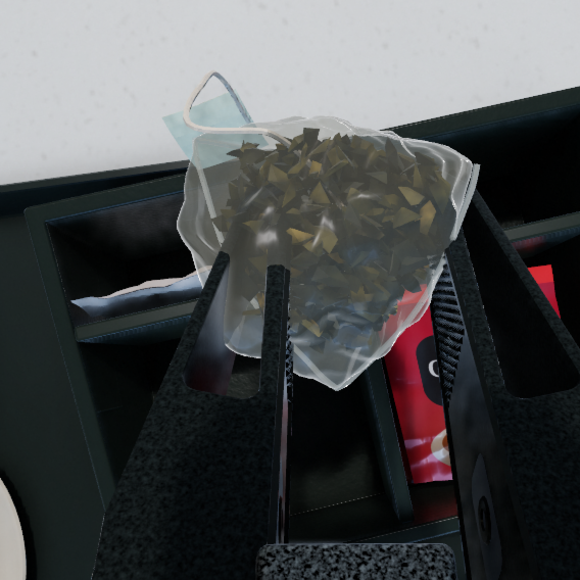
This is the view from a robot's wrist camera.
[INFO] the tea bag tag left/right of gripper: Left.
[INFO] fingers to the tea bag tag forward along the gripper's pointing direction: 0.045 meters.
